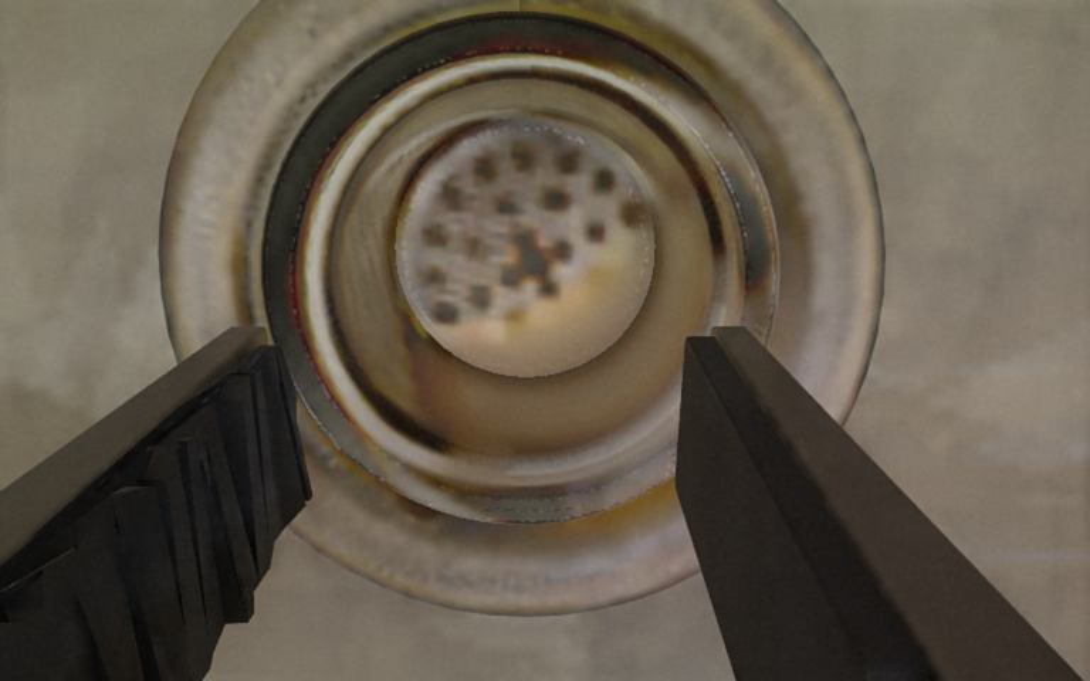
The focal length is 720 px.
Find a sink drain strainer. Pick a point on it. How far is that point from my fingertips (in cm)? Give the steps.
Where the fingertips would meet: pixel (490, 413), depth ≈ 8.1 cm
Sink drain strainer: pixel (513, 284), depth ≈ 15.3 cm
Forward = object depth - fingertip depth = 15.3 - 8.1 = 7.2 cm
Right of the fingertips ≈ -0.1 cm
Down from the fingertips ≈ -2.0 cm
Straight-line distance = √(forward² + right² + down²) = √(7.2² + (-0.1)² + (-2.0)²) = 7.5 cm
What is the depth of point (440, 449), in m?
0.124
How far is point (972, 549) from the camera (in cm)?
11.9
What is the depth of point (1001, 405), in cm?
11.3
